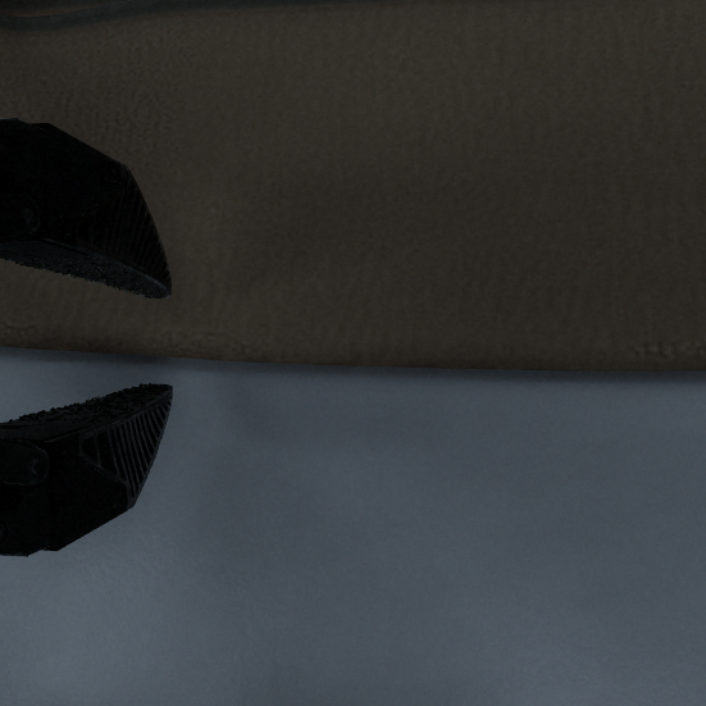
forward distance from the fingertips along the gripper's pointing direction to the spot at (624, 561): 0.7 centimetres
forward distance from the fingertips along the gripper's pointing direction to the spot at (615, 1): 4.7 centimetres
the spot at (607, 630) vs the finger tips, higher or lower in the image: lower
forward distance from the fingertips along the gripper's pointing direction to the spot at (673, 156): 3.4 centimetres
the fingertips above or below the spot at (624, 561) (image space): above
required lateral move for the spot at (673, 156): right
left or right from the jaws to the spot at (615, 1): right
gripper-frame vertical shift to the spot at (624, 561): down 7.6 centimetres
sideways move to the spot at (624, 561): right 16.4 centimetres
